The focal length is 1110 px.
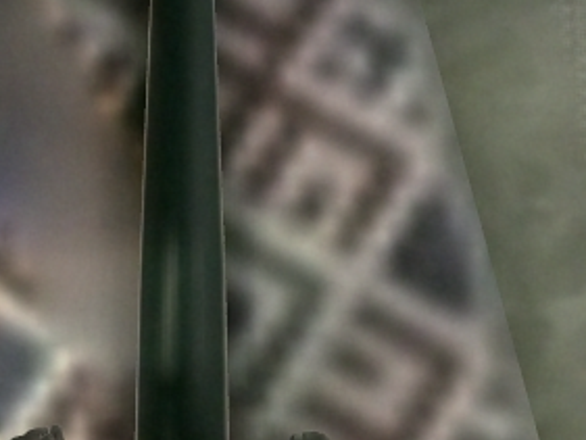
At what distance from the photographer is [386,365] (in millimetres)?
162

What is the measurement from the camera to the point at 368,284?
0.16 m

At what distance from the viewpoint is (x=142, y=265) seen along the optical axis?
0.15 metres

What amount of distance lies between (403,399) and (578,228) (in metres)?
0.04

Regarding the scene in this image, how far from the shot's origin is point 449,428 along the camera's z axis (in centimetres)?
16.1

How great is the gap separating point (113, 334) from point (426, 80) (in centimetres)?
6.0

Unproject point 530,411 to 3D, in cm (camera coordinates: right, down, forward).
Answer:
(3.4, 2.7, 16.1)

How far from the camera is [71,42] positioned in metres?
0.17

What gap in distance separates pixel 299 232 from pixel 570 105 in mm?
45

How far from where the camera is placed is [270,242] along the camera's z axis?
16.3 cm

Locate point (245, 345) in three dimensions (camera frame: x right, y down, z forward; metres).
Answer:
(-0.007, 0.018, 0.161)

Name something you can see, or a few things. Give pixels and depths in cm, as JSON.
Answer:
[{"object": "utensil", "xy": [184, 290], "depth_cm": 15.2}]

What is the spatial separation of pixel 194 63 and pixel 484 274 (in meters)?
0.05

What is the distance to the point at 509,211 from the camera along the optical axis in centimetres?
16.8

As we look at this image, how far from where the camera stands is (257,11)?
6.60 inches
